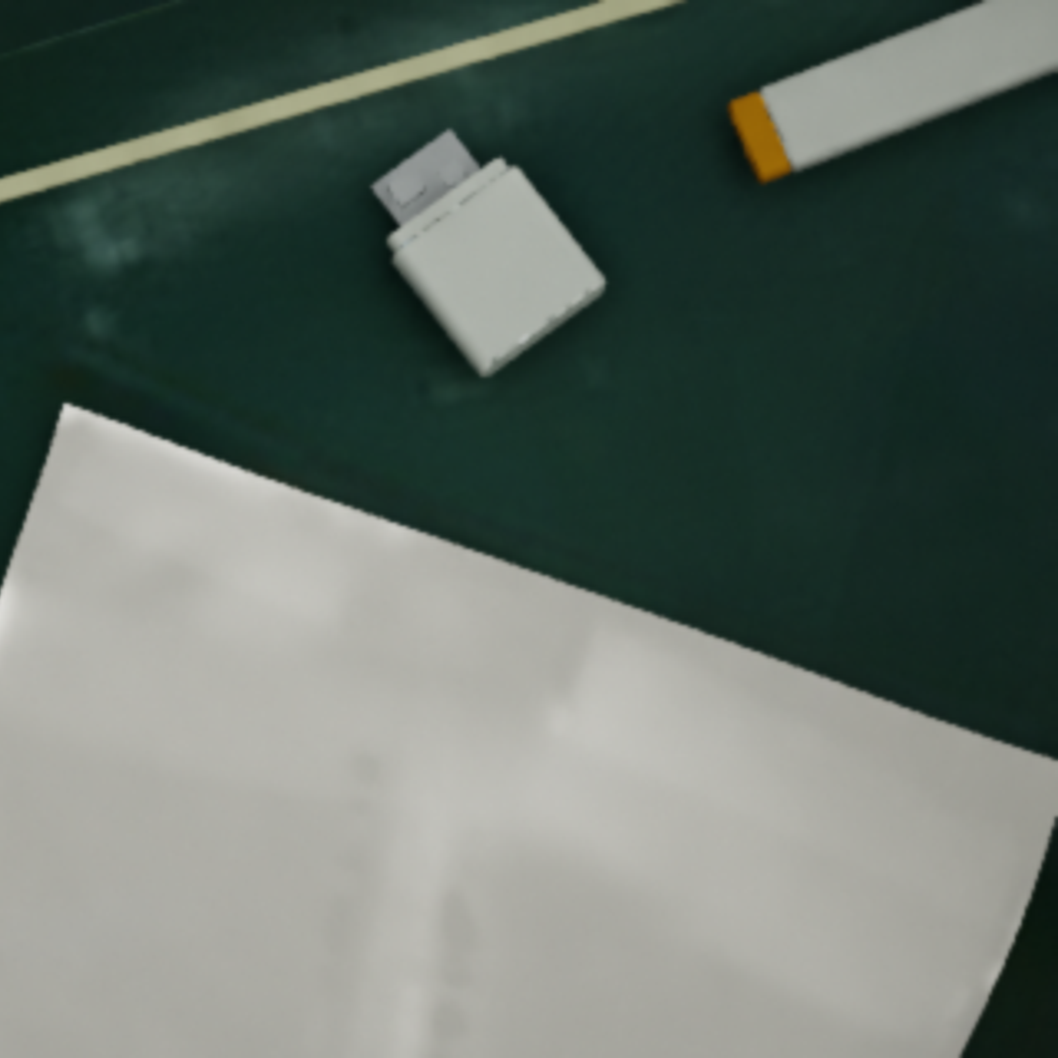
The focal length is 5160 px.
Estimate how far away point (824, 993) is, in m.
1.305
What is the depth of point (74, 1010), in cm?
131.5
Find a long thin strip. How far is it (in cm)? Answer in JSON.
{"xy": [74, 170], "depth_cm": 136.4}
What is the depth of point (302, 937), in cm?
131.6
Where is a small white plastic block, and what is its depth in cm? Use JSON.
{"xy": [447, 256], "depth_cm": 134.3}
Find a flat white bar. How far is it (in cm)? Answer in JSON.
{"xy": [993, 31], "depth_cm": 135.1}
